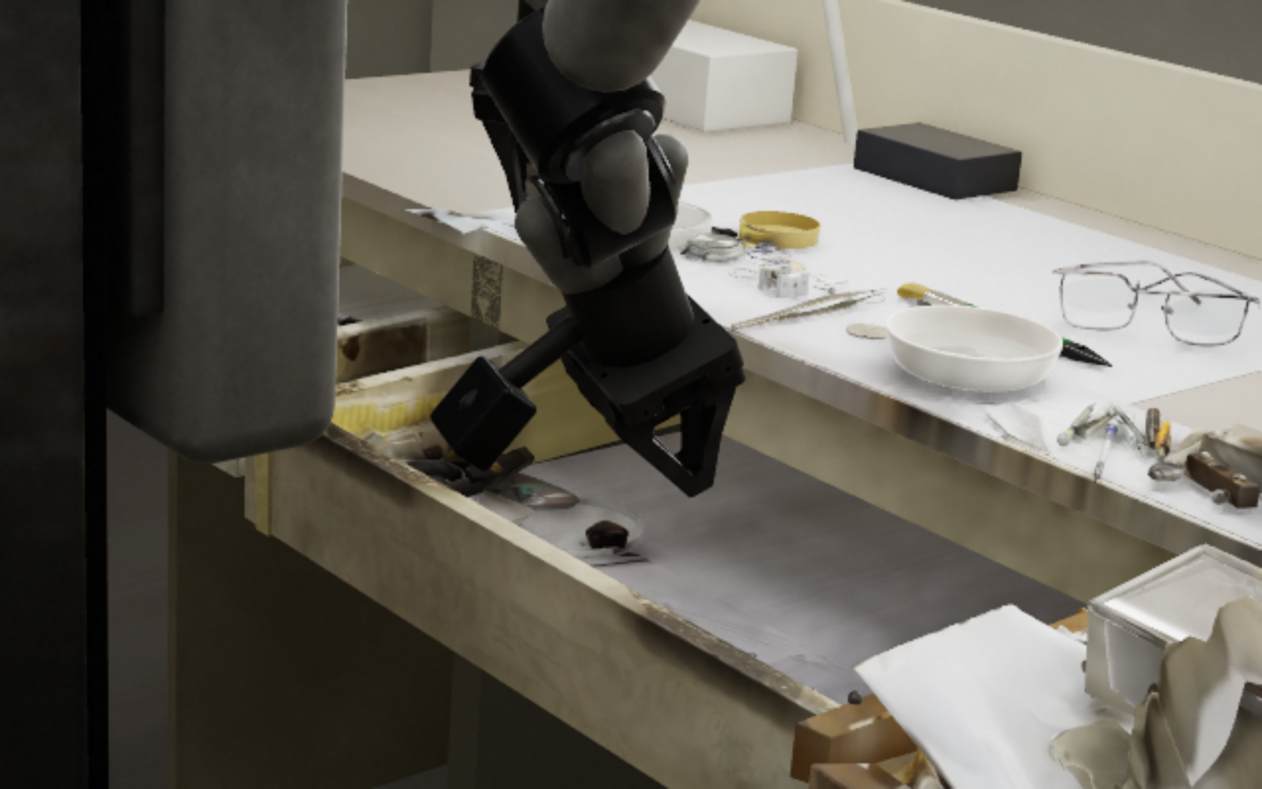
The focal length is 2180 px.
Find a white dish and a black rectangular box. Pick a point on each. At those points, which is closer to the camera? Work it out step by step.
White dish: at (941, 342), depth ~ 132.3 cm
Black rectangular box: at (941, 168), depth ~ 171.8 cm
Compare the depths: 132.3 < 171.8
Closer to the camera: white dish
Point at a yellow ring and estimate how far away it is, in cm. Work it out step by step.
Location: (783, 225)
Opposite edges: (739, 222), (819, 236)
Span in pixels = sqrt((819 - 739)**2 + (236 - 222)**2) = 81 px
Real span ~ 5.8 cm
Depth = focal length * real span / span in pixels = 2180 * 5.8 / 81 = 156.1 cm
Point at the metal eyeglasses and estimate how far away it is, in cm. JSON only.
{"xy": [1227, 318], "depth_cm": 137.6}
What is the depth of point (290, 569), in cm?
210.0
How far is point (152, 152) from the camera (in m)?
1.034
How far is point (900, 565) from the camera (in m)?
1.471
